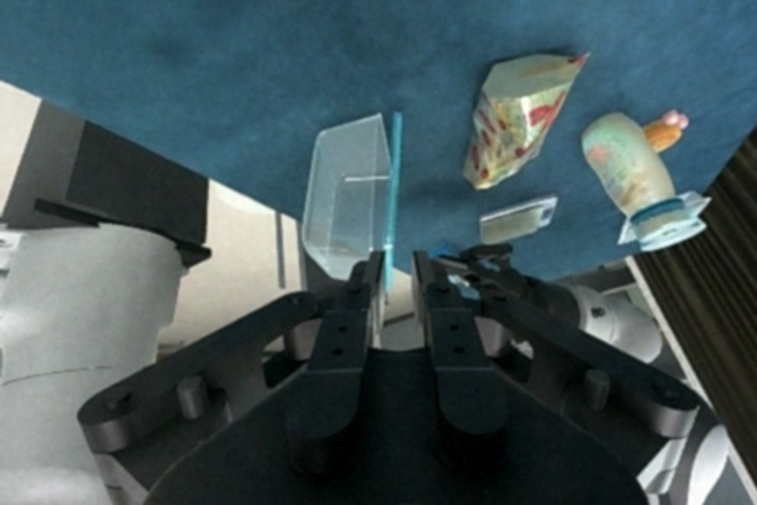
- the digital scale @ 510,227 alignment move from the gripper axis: right 7.2 inches, then down 3.8 inches
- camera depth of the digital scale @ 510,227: 21.7 inches
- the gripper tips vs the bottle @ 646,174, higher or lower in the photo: lower
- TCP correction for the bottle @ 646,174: right 9.6 inches, then up 0.8 inches
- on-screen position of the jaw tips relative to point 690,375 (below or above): above
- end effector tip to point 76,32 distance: 9.3 inches
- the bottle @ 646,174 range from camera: 12.8 inches
